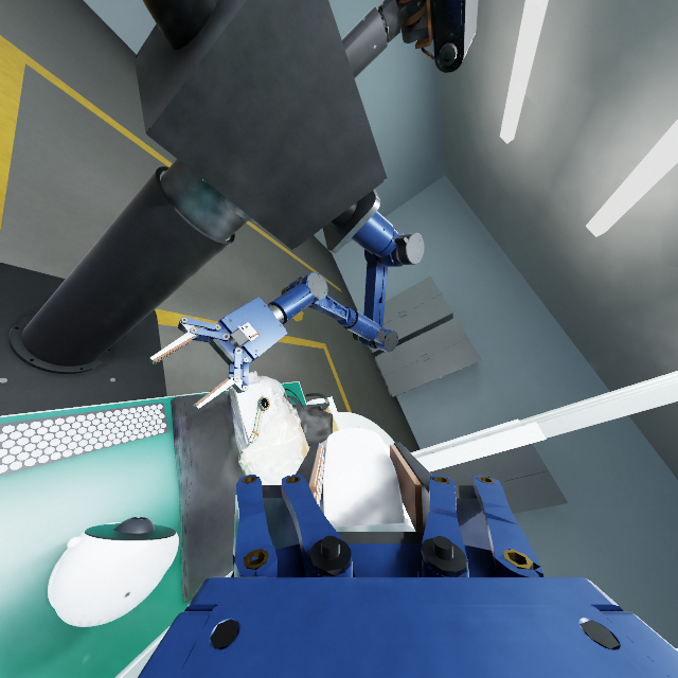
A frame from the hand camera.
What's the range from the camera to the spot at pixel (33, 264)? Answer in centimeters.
The distance from the camera to the spot at pixel (33, 264) is 98.4 centimeters.
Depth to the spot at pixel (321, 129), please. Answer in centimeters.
The spot at pixel (321, 129) is at a depth of 34.1 centimeters.
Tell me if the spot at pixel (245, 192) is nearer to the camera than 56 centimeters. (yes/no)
yes
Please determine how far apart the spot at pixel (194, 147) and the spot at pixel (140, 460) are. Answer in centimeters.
Going straight from the spot at pixel (194, 147) to the spot at pixel (140, 460) covers 49.5 centimeters.
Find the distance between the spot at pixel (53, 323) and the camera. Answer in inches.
The distance between the lens and the spot at pixel (53, 323) is 21.1 inches.
